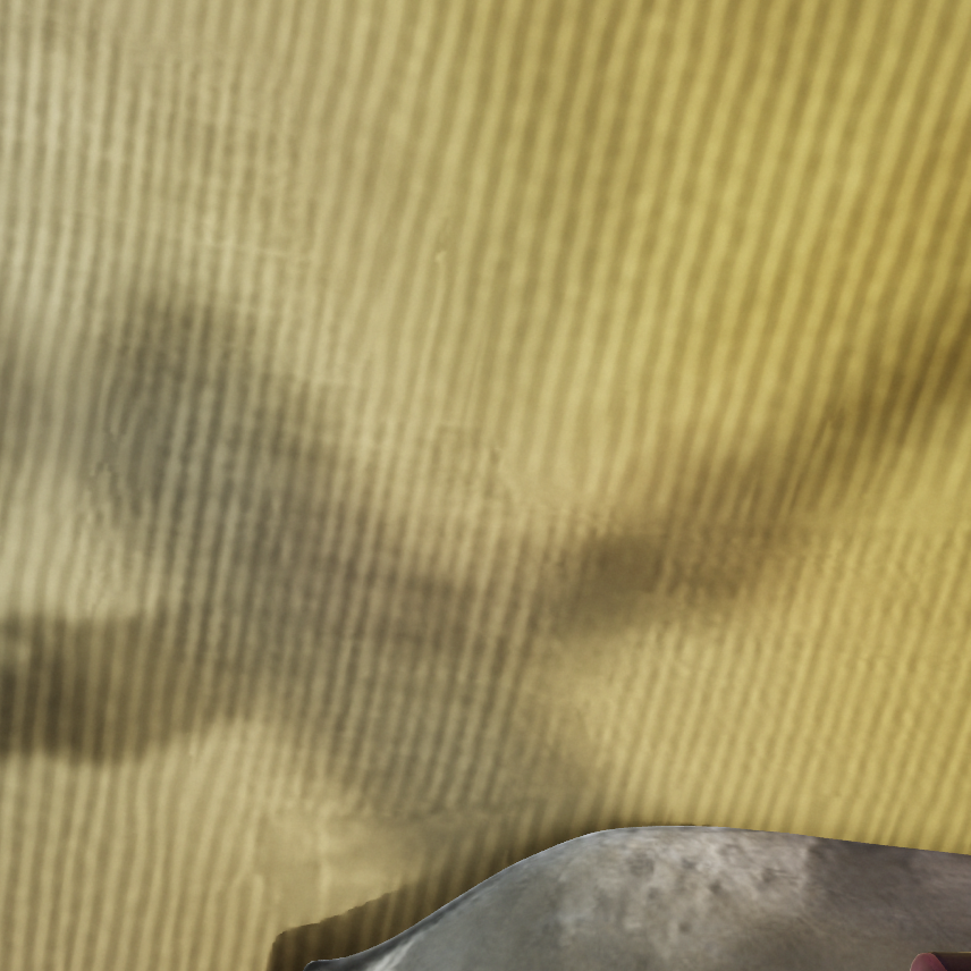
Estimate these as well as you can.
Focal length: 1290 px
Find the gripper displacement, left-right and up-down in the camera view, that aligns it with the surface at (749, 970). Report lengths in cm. right: 8.4 cm and down: 11.2 cm
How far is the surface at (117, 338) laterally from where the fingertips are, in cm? left: 7.0 cm
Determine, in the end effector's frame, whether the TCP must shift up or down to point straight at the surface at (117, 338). up
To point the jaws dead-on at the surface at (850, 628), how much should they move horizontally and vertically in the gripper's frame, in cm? right: 12.0 cm and down: 4.4 cm
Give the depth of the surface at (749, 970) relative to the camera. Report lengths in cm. 30.6 cm
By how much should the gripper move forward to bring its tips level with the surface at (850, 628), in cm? 21.2 cm
